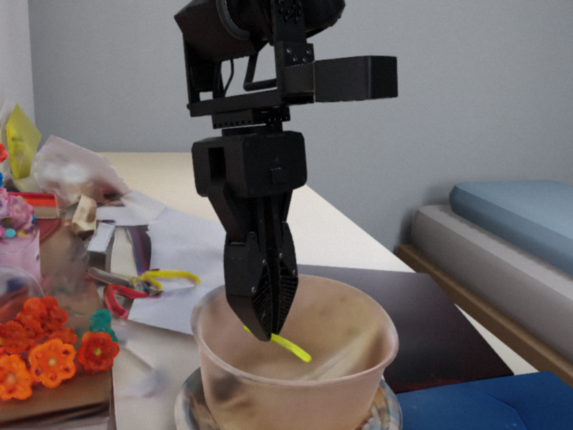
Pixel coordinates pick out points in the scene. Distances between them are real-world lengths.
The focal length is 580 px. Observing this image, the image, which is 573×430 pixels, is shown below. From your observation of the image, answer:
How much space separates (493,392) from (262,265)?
283 mm

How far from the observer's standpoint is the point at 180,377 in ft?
1.935

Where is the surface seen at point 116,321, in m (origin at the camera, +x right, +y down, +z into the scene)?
(-0.201, 0.126, 0.689)

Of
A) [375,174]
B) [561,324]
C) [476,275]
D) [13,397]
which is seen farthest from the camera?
[375,174]

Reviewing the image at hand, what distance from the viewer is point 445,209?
234.9 centimetres

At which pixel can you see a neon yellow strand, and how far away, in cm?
[298, 353], 46.9 cm

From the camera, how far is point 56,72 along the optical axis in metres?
1.969

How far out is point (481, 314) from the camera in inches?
75.47

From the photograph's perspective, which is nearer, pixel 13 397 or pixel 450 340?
pixel 13 397

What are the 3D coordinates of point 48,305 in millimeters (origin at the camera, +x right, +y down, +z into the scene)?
(-251, 95, 617)

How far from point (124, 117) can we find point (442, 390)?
1743mm

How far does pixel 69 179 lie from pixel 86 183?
0.033 meters

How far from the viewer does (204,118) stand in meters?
2.148

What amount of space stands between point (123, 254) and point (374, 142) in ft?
5.387

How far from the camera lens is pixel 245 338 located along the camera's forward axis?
56.2cm

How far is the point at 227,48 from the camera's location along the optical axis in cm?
45.4

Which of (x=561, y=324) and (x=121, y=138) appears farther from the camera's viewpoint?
(x=121, y=138)

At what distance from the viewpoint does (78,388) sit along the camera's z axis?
21.60 inches
